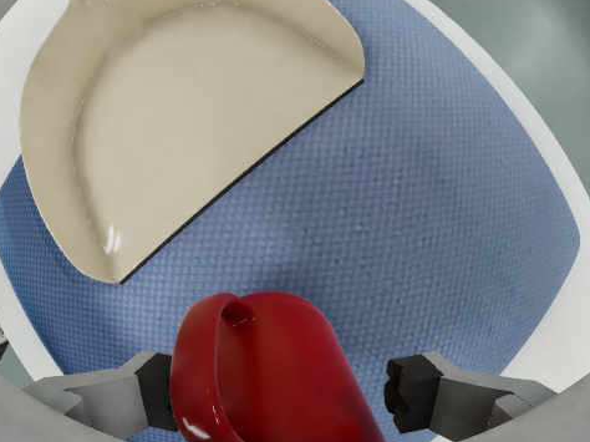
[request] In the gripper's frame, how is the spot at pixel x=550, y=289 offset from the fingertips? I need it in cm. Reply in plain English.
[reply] Using the gripper's own axes, the move from the fingertips to the spot at pixel x=550, y=289 is 22.0 cm to the right, 1.8 cm down and 8.9 cm forward.
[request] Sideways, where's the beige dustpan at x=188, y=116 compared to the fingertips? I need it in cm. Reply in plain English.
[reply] To be in line with the beige dustpan at x=188, y=116, the fingertips should slide 6.5 cm to the left.
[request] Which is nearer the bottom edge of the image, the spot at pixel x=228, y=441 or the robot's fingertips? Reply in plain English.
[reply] The spot at pixel x=228, y=441 is closer to the bottom edge than the robot's fingertips.
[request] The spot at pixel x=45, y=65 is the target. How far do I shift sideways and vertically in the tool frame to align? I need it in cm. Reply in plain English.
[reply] The alignment correction needed for the spot at pixel x=45, y=65 in the end effector's frame is 17.3 cm to the left and 14.9 cm up.
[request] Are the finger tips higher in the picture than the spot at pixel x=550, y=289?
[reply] Nope.
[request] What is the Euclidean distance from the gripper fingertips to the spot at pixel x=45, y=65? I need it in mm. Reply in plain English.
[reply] Measured at the fingertips, my distance to the spot at pixel x=45, y=65 is 232 mm.
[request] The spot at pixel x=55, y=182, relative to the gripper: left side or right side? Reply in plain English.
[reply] The spot at pixel x=55, y=182 is positioned to the gripper's left.
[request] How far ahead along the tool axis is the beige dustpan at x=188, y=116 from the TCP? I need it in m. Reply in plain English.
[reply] The approach depth from the fingertips to the beige dustpan at x=188, y=116 is about 0.085 m.
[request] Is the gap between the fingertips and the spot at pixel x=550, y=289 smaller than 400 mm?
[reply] yep
